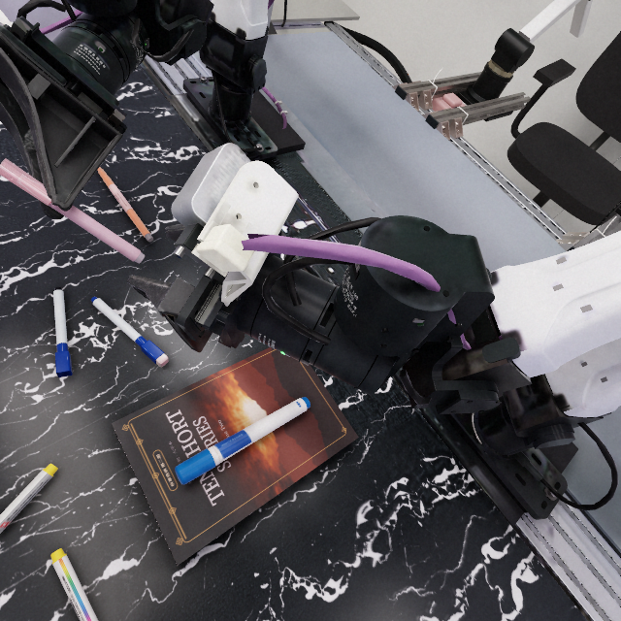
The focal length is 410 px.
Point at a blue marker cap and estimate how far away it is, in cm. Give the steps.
Location: (161, 359)
Edges: (136, 338), (166, 363)
Size in pixels = sqrt((166 - 136)**2 + (363 - 338)**2) = 39 px
Actual size ~ 4.3 cm
Distance from the camera = focal length * actual size / size in pixels = 410 * 4.3 / 39 = 45.2 cm
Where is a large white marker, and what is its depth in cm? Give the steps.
Location: (240, 438)
Edges: (212, 456), (310, 402)
Size in pixels = sqrt((310 - 212)**2 + (456 - 402)**2) = 112 px
Actual size ~ 11.2 cm
Distance from the camera = focal length * actual size / size in pixels = 410 * 11.2 / 112 = 41.0 cm
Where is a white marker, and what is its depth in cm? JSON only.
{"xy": [59, 301], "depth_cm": 44.4}
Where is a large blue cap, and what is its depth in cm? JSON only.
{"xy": [199, 466], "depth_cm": 36.7}
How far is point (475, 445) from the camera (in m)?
0.489
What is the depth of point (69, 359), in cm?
41.4
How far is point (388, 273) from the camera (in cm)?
19.3
